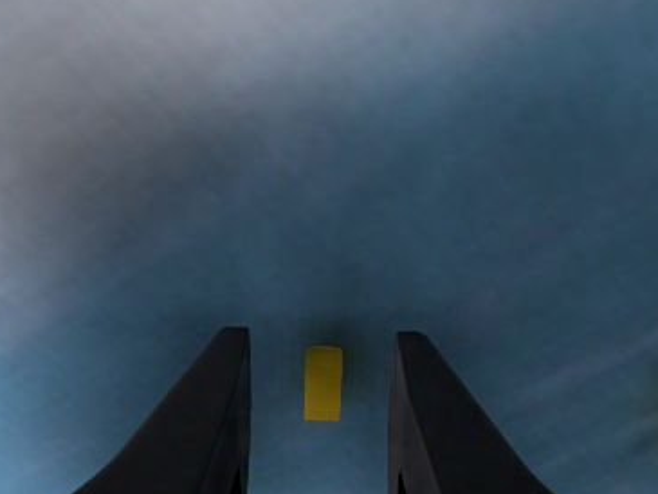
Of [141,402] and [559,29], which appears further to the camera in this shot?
[141,402]

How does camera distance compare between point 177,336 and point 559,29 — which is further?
point 177,336

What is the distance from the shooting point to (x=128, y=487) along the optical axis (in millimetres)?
75

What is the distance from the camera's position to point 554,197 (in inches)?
4.31

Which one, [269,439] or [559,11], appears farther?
[269,439]

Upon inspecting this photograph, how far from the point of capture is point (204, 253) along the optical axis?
0.373ft

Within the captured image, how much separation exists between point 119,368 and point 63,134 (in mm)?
31

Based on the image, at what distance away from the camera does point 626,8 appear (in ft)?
0.321

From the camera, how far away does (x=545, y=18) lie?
9.8 centimetres

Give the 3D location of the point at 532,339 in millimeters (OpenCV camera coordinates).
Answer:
(23, 10, 121)

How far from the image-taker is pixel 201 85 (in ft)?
0.335

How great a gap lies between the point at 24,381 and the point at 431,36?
6.2 centimetres

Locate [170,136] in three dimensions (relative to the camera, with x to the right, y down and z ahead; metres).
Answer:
(-0.016, -0.011, 0.105)

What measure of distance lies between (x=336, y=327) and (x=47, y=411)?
37mm

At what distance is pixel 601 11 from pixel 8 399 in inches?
3.10

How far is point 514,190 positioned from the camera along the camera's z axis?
0.109 meters

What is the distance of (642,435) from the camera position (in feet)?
0.424

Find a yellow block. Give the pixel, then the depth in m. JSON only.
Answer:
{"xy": [318, 377], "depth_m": 0.119}
